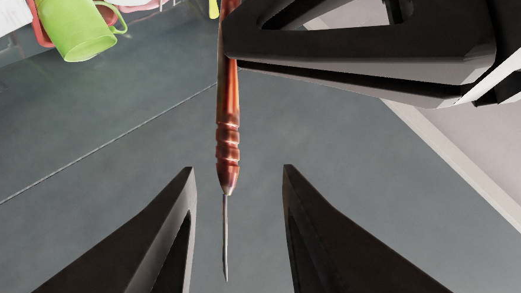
Tell me how much farther the gripper must advance to line up with the small white papers seen at (0,13).
Options: 21.0 cm | 30.2 cm | 14.7 cm
30.2 cm
Does the green plastic cup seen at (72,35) lie closer than 20 cm to the tips of the claw?
Options: Yes | No
No
How should I move, left or right, to get my gripper in line with the surface at (84,183)?
Options: left | right
left
Left or right of the claw is the small white papers seen at (0,13)?
Options: left | right
left
What lateral offset do the fingertips have to make up to be aligned with the red-orange screwdriver?
0.4 cm left
Is the surface at (259,49) beyond where the jaws end up after a 5 cm advance along their pointing direction?
Options: No | Yes
No
